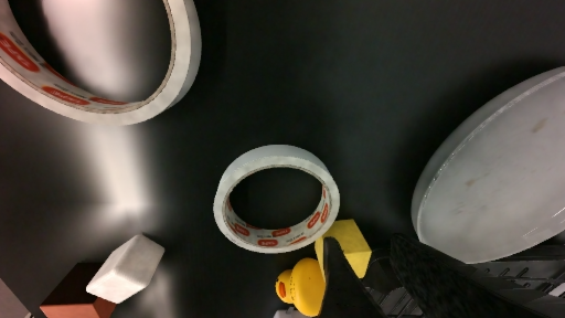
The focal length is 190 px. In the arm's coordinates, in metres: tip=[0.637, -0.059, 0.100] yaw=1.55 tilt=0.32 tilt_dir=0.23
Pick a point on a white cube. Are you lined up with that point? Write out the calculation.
White cube: at (138, 272)
Where the gripper would land: (332, 191)
Error right in the picture ≈ -0.153 m
Error up in the picture ≈ -0.034 m
Picture right, in the arm's axes = (cos(yaw), sin(yaw)) = (cos(1.55), sin(1.55)) = (0.021, 1.000)
Picture up, in the arm's axes = (-sin(yaw), cos(yaw)) = (-1.000, 0.021)
Move = error right · picture right + error up · picture up = -0.153 · (0.021, 1.000) + (-0.034) · (-1.000, 0.021) = (0.031, -0.154) m
Goal = tip + move = (0.637, -0.059) + (0.031, -0.154) = (0.668, -0.213) m
Distance to move = √(0.031² + (-0.154)²) = 0.157 m
Lined up (within 0.02 m)? 0.157 ≥ 0.02, so no
